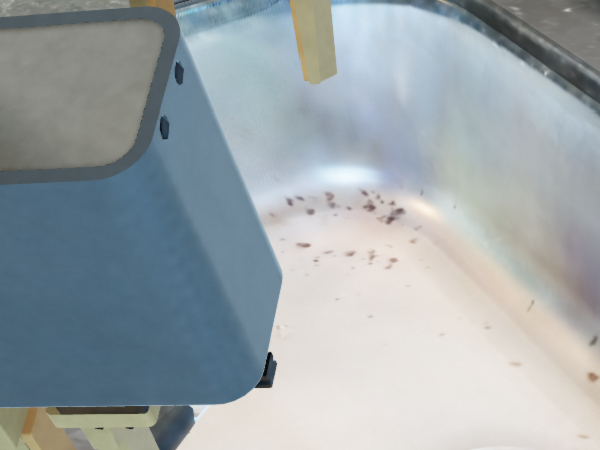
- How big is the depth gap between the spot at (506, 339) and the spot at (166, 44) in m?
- It's 0.689 m deeper.
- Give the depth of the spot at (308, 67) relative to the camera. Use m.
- Roughly 0.682 m from the viewpoint.
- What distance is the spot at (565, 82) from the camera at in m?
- 1.063 m or so.
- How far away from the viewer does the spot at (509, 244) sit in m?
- Looks like 1.154 m.
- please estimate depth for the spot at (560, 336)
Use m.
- I'd say 1.116 m.
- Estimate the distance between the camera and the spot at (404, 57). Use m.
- I'd say 1.166 m.
